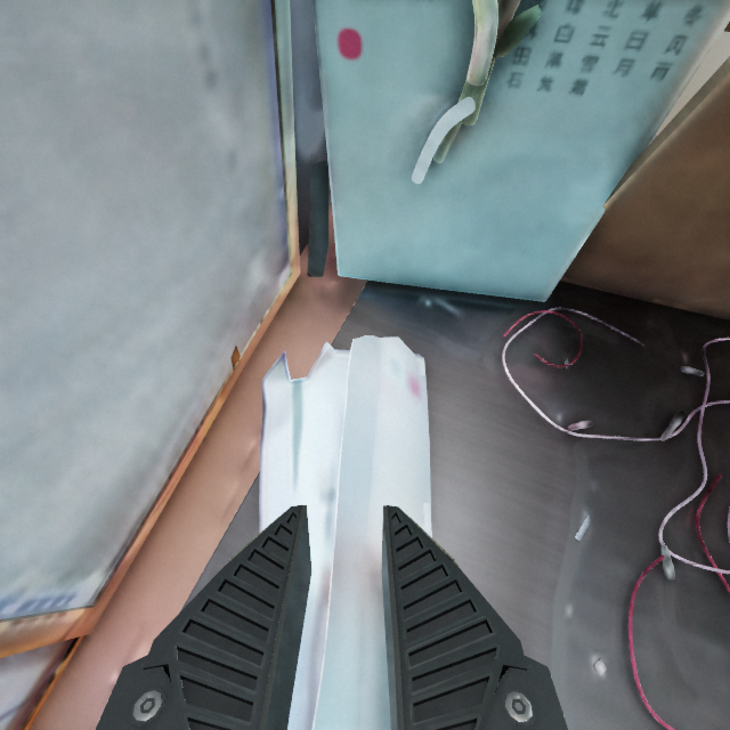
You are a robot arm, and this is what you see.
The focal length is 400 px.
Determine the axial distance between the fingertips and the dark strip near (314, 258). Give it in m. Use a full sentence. The remaining forward travel before the fingers are even with the dark strip near (314, 258) is 0.205 m.
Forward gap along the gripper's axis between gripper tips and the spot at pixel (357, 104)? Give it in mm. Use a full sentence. The forward offset of the spot at pixel (357, 104) from the gripper's fingertips along the gripper's axis is 123 mm.
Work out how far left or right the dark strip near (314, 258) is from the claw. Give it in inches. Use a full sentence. The side offset from the fingertips to the dark strip near (314, 258) works out to 1.2 in left.
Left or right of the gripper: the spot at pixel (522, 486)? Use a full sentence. To center on the spot at pixel (522, 486), the arm must translate right.
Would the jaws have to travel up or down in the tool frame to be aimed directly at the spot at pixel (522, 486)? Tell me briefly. Move the gripper down.
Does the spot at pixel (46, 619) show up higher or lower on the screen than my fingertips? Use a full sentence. In the photo, the spot at pixel (46, 619) appears lower than the fingertips.
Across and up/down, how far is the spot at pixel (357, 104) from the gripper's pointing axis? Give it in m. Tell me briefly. Move 0.002 m right and 0.126 m up.
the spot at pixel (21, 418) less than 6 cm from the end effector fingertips No.
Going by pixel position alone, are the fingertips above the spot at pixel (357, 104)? No.
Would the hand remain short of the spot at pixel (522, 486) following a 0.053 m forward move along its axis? Yes.
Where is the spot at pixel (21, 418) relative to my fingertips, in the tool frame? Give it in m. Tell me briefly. Go 0.092 m left, 0.035 m up and 0.013 m forward.
